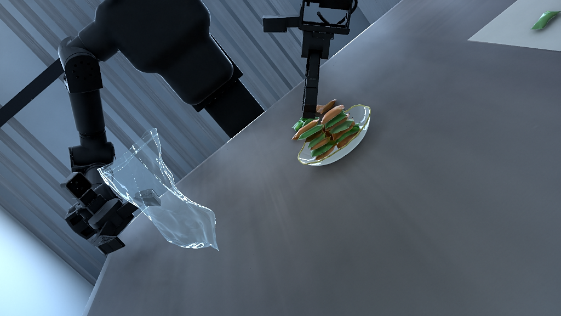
depth from camera for pixel (444,201)
Report lengths in cm. A rough figure will do.
Maybe 54 centimeters.
Distance of the green candy @ (544,22) from the lens? Report lengths in cm. A rough figure will do.
69 centimeters from the camera.
In this image, which is closer: pixel (486,227) or the clear bag @ (147,175)?
Pixel (486,227).
The green candy @ (544,22) to the clear bag @ (147,175), how far? Report lengths in cm. A rough figure will do.
That's roughly 64 centimeters.
How far away does pixel (85,220) sit from the point where this was shot? Report lengths in cm. A rough figure will do.
I'd estimate 112 centimeters.
Tell me how far it is between pixel (412,6) and pixel (85,220). Report lengths in cm. A rough figure will do.
Best guess: 99 centimeters.
